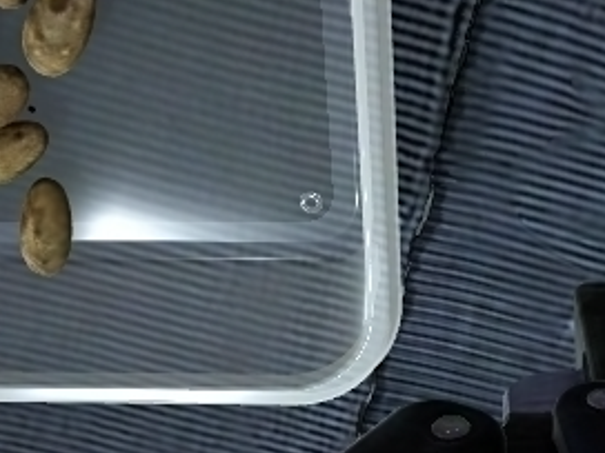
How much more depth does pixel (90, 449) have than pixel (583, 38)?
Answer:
About 2.5 in further away.
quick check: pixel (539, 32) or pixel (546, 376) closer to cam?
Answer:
That would be pixel (546, 376).
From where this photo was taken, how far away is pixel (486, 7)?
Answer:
Looks like 8.5 in.
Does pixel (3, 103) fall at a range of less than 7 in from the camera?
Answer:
no
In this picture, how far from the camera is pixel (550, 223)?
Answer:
Close to 9.3 in.
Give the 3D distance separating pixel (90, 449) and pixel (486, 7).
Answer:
Just about 6.0 in.
